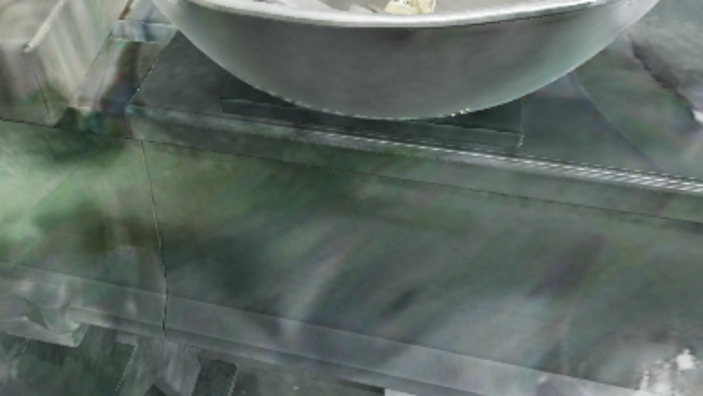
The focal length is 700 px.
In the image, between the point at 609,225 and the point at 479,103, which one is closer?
the point at 479,103

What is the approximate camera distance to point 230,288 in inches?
17.91

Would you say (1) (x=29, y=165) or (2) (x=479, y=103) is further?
(1) (x=29, y=165)

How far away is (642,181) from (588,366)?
0.148 m

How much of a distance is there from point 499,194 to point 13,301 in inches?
13.67

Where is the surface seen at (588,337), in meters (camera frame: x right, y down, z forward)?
(0.133, 0.078, 0.422)

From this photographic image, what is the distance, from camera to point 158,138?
37.0cm

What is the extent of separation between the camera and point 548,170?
337 mm

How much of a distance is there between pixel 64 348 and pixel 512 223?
1.878 ft

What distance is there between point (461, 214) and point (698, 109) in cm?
12.7

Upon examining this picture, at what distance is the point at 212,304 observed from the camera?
1.532 feet

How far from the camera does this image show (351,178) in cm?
37.7

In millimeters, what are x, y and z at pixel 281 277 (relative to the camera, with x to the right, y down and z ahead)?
(-46, 50, 440)

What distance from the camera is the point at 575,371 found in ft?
1.444

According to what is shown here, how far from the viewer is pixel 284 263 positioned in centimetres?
43.1

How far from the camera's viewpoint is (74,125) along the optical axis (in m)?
0.375
